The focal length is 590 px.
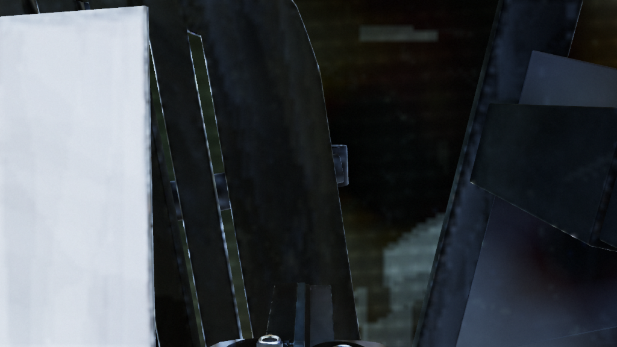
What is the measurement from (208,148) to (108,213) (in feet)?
0.61

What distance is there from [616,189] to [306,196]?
0.652 ft

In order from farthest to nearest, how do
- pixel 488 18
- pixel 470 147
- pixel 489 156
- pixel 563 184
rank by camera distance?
pixel 488 18
pixel 470 147
pixel 489 156
pixel 563 184

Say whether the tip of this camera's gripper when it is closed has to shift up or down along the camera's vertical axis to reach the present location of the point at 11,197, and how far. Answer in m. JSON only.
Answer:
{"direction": "up", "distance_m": 0.031}

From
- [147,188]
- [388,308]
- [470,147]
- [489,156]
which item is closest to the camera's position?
[147,188]

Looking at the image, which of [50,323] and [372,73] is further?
[372,73]

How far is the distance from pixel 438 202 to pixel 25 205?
67.9 cm

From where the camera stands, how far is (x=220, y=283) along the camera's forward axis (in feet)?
1.01

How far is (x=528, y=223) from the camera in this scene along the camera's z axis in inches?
25.91

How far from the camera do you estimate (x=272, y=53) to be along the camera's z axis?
0.31m

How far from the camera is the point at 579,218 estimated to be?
39.2 centimetres

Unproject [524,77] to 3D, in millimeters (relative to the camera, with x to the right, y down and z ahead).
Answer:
(235, -105, 638)

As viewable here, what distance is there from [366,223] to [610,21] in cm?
39.8

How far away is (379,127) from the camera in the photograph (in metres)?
0.75

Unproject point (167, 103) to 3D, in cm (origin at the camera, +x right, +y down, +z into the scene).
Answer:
(-7.1, -3.6, 29.7)

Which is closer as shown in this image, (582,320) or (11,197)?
(11,197)

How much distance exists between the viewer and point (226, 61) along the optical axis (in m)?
0.30

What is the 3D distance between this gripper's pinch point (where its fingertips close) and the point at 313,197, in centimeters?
18.1

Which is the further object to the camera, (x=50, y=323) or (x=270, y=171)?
(x=270, y=171)

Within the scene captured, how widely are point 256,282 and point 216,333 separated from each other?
0.04 meters

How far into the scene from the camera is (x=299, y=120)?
0.31 meters

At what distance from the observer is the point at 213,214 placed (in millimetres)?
304

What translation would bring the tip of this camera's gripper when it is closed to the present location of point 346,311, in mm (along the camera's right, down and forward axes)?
(23, 41, 192)

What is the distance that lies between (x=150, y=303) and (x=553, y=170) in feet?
1.30

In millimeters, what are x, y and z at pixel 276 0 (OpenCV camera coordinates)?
(-17, -91, 309)

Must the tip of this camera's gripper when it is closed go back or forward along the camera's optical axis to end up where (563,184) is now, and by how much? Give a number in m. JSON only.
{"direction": "forward", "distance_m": 0.289}

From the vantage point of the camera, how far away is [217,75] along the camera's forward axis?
29.9 centimetres
